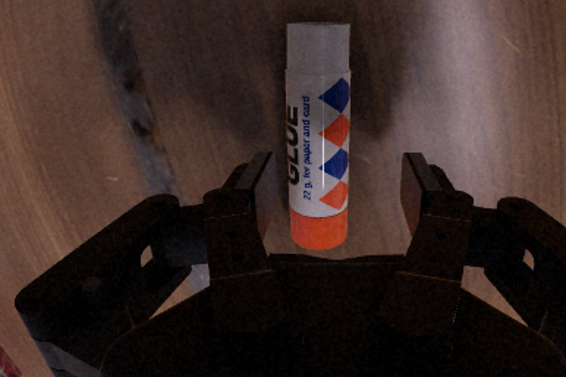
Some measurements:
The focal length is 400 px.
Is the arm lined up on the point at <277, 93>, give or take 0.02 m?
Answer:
No.
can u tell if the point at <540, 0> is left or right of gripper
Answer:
right
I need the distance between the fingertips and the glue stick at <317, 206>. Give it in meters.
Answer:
0.020
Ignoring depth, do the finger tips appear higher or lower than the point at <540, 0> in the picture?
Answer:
Lower.
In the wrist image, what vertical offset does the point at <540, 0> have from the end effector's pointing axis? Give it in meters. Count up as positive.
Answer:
0.073
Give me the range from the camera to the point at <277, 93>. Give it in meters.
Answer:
0.176
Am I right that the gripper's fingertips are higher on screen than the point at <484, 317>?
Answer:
Yes.
